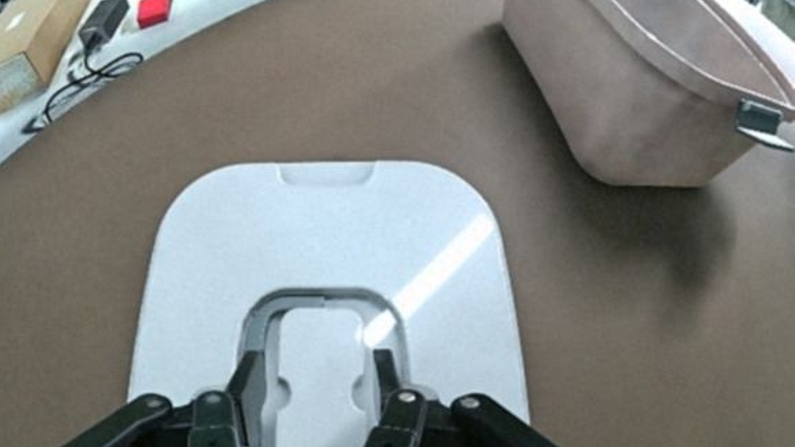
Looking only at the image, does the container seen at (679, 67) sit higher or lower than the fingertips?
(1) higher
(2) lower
(1) higher
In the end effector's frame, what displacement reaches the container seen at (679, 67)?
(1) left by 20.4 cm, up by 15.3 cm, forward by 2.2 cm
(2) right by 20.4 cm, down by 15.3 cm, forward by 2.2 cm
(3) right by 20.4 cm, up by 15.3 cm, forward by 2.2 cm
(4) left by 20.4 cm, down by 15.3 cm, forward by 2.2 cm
(3) right by 20.4 cm, up by 15.3 cm, forward by 2.2 cm
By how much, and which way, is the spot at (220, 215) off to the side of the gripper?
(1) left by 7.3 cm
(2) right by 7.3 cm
(1) left by 7.3 cm
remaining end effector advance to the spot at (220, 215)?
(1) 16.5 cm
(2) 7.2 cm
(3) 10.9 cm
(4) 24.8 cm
(3) 10.9 cm
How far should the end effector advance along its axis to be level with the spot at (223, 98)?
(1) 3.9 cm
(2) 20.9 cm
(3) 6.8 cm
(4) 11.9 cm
(2) 20.9 cm
